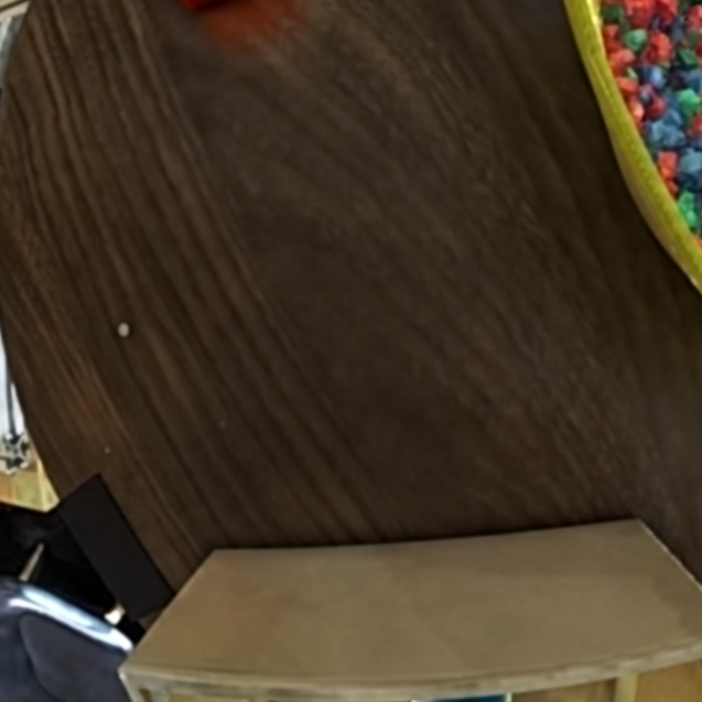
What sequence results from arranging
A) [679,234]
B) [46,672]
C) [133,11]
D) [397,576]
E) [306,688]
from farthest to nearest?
1. [46,672]
2. [133,11]
3. [397,576]
4. [306,688]
5. [679,234]

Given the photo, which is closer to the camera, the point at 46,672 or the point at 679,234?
the point at 679,234

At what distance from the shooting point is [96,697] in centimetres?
101.3

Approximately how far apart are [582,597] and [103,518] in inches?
5.89

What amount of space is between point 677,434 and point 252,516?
0.424ft

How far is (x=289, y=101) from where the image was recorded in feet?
0.439

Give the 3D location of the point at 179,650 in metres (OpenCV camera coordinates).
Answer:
(-0.042, 0.062, 0.093)

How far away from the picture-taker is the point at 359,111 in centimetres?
13.1

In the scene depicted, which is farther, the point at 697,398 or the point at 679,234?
the point at 697,398

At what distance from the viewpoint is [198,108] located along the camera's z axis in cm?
13.8

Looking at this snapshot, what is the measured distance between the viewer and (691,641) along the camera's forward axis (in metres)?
0.066

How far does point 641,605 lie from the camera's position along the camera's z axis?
0.082m

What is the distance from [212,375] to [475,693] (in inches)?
4.22

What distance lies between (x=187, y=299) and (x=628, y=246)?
0.125 metres

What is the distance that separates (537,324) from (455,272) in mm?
26

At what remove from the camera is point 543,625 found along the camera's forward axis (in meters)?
0.085

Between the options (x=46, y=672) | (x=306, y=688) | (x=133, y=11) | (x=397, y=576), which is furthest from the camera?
(x=46, y=672)

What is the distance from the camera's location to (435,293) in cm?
13.1

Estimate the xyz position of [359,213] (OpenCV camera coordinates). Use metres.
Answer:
(0.001, -0.037, 0.133)

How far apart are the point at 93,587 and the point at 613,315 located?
1.716 metres

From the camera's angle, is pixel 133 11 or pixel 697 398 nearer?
pixel 697 398

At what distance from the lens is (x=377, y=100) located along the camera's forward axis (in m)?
0.130

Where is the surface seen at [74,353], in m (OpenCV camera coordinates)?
(-0.092, -0.002, 0.150)
